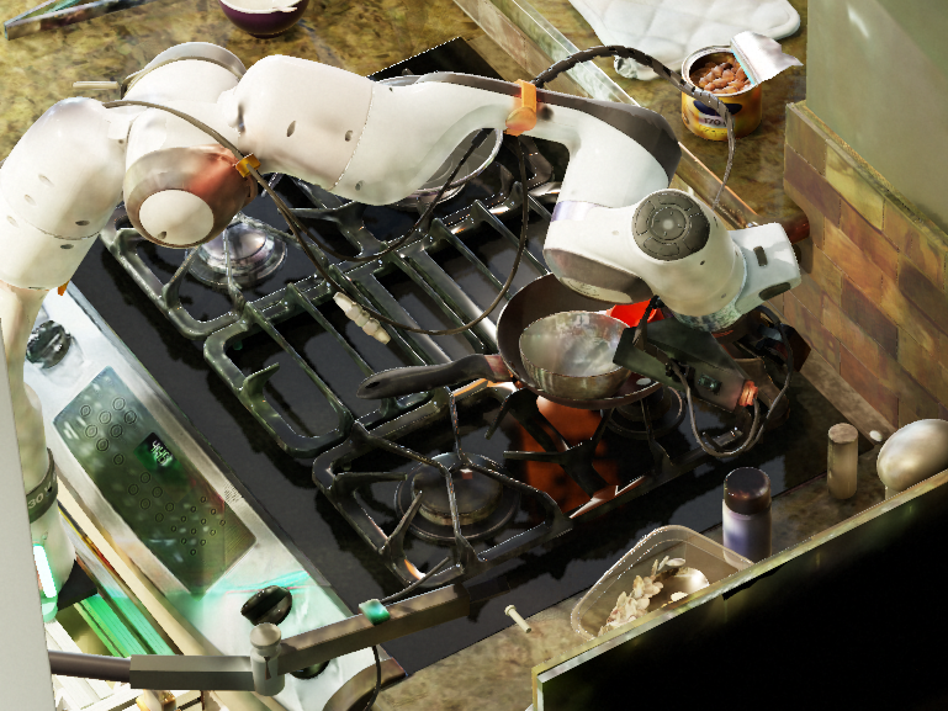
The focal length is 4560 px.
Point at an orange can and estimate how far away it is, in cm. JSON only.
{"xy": [760, 56], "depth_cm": 471.4}
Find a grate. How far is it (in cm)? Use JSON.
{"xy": [238, 329], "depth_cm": 473.4}
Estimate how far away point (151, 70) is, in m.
4.236
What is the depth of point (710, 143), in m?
4.723
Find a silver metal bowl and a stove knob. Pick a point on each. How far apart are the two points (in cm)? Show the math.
Silver metal bowl: at (559, 359), depth ≈ 462.6 cm
Stove knob: at (277, 605), depth ≈ 449.5 cm
Gap across the image ≈ 36.6 cm
Depth gap = 462.6 − 449.5 = 13.1 cm
Straight-line distance = √(gap across the image² + depth gap²) = √(36.6² + 13.1²) = 38.9 cm
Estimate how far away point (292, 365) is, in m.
4.734
